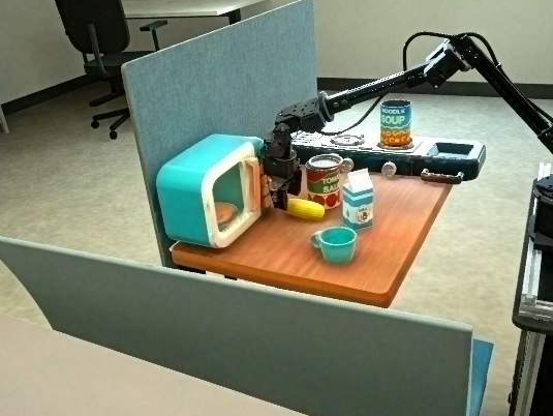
| camera distance difference the spot at (392, 134) vs the spot at (70, 262) | 397 mm |
| the teal cup at (335, 248) z distance from camera | 857 mm |
| measured distance the noodle soup can at (395, 134) to the teal cup at (335, 248) | 413 mm |
| the noodle soup can at (395, 134) range from camera | 1173 mm |
| the spot at (194, 71) z-depth | 989 mm |
